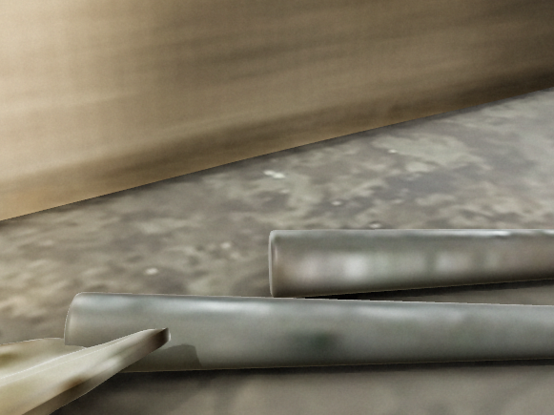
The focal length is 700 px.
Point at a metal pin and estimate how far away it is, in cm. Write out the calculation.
Position in the image: (309, 268)
Endpoints: (484, 229), (484, 284)
Apparent size = 284 - 229 = 55 px
Real size: about 1.5 cm
Depth = focal length * real size / apparent size = 700 * 1.5 / 55 = 19.1 cm
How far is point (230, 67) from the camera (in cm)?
24.7
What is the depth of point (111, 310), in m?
0.155
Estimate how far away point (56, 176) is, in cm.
22.8
